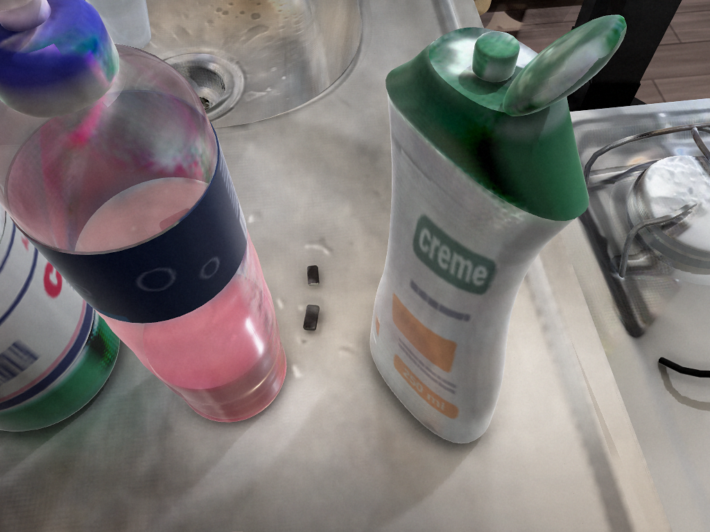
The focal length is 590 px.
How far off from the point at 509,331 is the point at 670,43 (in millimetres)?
1945

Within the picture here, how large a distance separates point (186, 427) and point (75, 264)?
0.168m

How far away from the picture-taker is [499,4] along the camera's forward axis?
1.992 metres

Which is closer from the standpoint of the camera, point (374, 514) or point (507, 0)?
point (374, 514)

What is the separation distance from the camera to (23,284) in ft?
0.786

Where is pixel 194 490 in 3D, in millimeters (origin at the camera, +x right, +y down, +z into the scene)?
(-80, 112, 294)

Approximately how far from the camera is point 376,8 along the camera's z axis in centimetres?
49.6

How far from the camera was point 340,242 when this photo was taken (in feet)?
1.218

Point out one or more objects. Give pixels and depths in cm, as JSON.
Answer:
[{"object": "pink dish soap bottle", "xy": [105, 226], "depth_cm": 15.2}, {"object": "cream cleaner bottle", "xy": [433, 305], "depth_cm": 21.5}]

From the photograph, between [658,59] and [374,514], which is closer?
[374,514]

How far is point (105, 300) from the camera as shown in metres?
0.185

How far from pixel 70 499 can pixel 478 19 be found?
1.437ft

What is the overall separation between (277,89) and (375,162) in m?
0.286

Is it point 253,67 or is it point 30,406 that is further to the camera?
point 253,67

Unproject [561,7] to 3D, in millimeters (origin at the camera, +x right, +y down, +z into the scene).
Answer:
(697, -872, 1983)

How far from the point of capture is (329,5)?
621 mm

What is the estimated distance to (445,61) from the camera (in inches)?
6.14

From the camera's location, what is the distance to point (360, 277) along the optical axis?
1.175 feet
